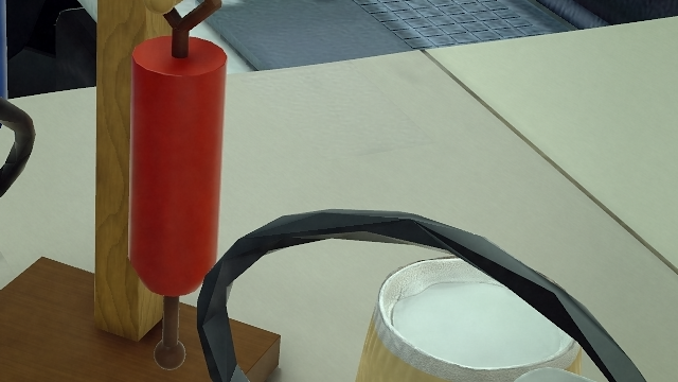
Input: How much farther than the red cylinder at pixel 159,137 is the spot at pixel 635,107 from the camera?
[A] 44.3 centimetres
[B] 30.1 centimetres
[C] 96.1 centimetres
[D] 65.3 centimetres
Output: [B]
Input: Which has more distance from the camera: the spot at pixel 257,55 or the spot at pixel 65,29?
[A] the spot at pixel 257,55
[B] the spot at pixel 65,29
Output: [B]
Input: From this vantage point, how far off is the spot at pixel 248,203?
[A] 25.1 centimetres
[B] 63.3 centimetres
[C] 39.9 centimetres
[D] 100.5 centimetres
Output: [B]
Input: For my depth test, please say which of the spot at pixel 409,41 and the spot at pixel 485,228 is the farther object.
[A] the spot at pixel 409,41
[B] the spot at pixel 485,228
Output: [A]
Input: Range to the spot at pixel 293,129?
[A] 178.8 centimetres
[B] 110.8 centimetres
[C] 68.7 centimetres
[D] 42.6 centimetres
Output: [C]
